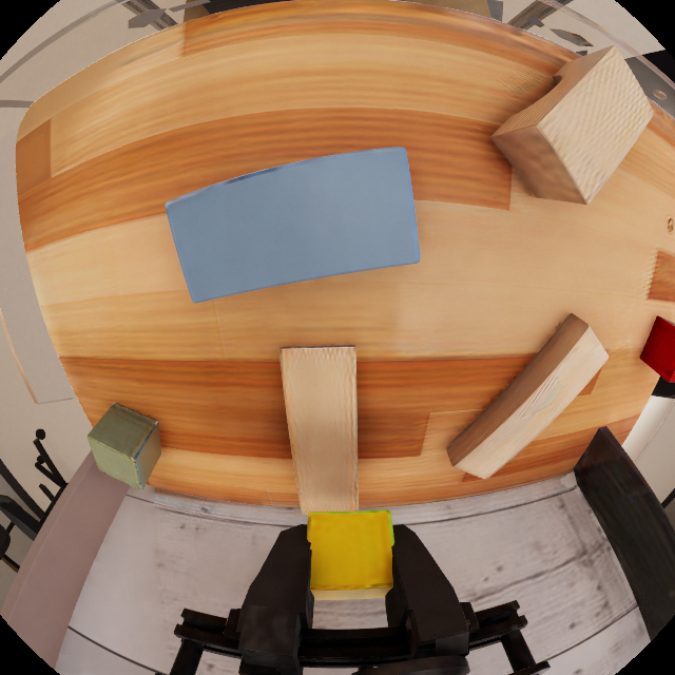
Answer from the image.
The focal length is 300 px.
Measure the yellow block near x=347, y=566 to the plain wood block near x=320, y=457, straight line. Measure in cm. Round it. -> 5cm
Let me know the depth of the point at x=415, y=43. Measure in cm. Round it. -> 6cm
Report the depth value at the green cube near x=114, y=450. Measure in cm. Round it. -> 11cm
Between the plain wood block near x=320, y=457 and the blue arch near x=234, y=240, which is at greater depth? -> the plain wood block
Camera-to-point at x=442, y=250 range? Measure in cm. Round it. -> 10cm
